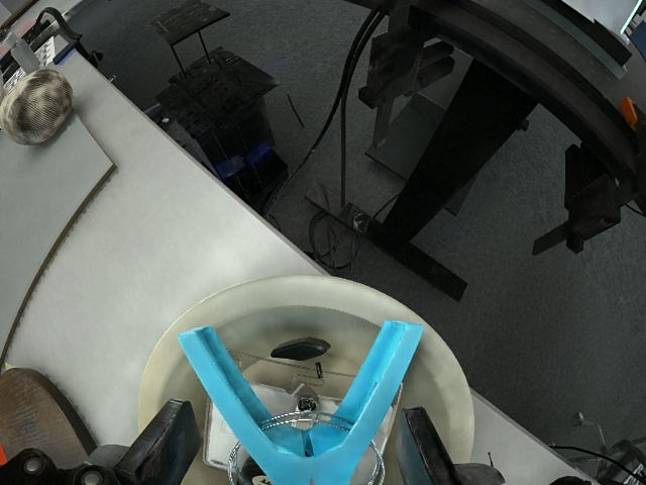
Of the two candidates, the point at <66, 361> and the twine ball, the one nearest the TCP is the point at <66, 361>.
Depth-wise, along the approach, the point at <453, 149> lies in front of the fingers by 30.1 cm.
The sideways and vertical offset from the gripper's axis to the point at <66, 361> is 17.8 cm left and 3.1 cm down.
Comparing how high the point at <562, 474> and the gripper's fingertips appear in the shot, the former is lower.
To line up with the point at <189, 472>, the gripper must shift left.
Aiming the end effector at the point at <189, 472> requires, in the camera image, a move down.
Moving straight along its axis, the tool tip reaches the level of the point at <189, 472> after 0.8 cm.
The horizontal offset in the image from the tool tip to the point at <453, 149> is 20.3 cm right.
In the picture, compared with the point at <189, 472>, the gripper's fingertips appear higher.
